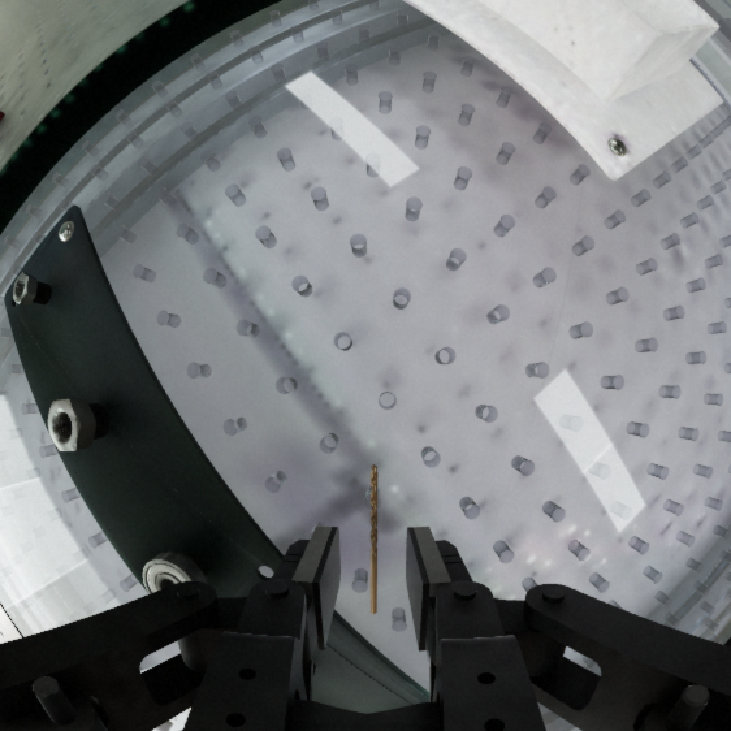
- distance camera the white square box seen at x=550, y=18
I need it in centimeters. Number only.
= 10.1
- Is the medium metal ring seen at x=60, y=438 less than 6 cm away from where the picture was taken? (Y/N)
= N
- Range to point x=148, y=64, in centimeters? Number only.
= 13.8
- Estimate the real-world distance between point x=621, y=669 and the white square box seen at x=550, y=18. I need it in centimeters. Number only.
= 23.0
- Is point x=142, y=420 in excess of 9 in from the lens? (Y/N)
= N
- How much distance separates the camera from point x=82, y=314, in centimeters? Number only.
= 12.3
